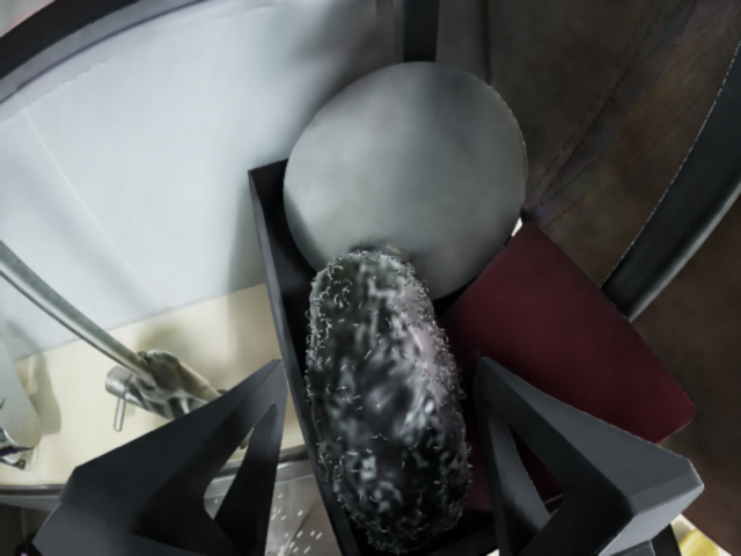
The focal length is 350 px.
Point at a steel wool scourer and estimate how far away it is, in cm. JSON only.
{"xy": [361, 380], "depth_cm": 9.6}
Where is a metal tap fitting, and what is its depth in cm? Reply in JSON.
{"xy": [119, 379], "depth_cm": 16.2}
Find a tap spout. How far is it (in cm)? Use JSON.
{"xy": [15, 265], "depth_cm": 7.1}
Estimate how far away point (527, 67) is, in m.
0.155
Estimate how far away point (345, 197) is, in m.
0.161
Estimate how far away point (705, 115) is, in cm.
6.5
